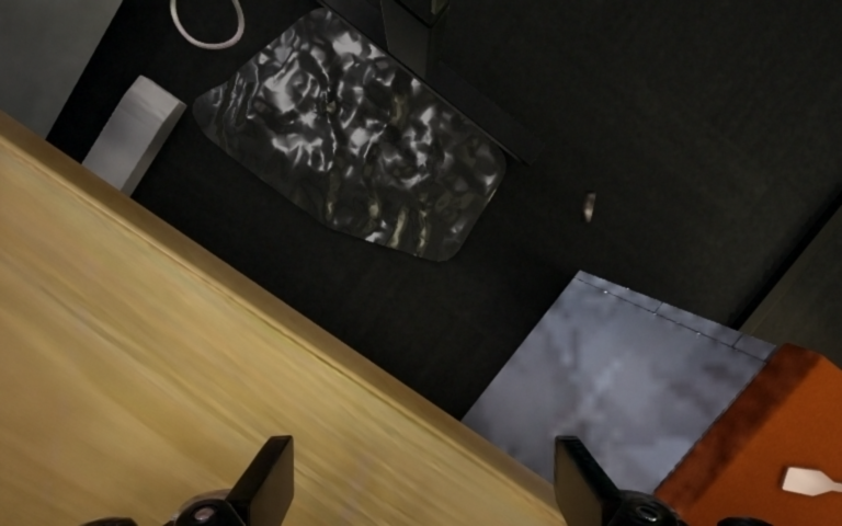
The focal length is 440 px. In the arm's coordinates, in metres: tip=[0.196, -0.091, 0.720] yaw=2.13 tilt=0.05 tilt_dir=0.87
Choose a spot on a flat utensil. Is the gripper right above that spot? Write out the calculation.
Flat utensil: pixel (805, 486)
Where the gripper would land: (415, 247)
Gap right in the image: about 0.333 m
Gap up in the image: about -0.156 m
Image right, in the arm's axes = (cos(yaw), sin(yaw)) = (cos(2.13), sin(2.13)) = (-0.531, 0.848)
Image up, in the arm's axes = (-sin(yaw), cos(yaw)) = (-0.848, -0.531)
Move = gap right * image right + gap up * image up = 0.333 * (-0.531, 0.848) + (-0.156) * (-0.848, -0.531) = (-0.045, 0.365) m
New position = tip + move = (0.196, -0.091) + (-0.045, 0.365) = (0.151, 0.274) m
Length of the move = sqrt((-0.045)^2 + 0.365^2) = 0.368 m
Lined up (within 0.02 m)? 0.368 >= 0.02, so no
